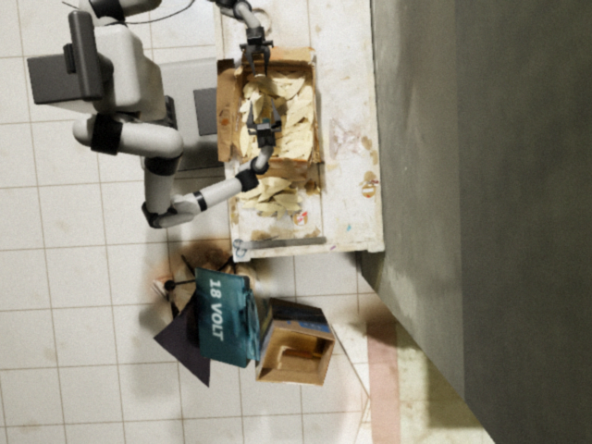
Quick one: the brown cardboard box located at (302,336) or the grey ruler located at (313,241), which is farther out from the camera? The brown cardboard box.
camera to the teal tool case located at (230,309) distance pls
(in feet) Approx. 6.9 ft.
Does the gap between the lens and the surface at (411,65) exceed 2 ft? Yes.
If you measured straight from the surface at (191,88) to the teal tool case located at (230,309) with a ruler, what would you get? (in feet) Approx. 3.2 ft.
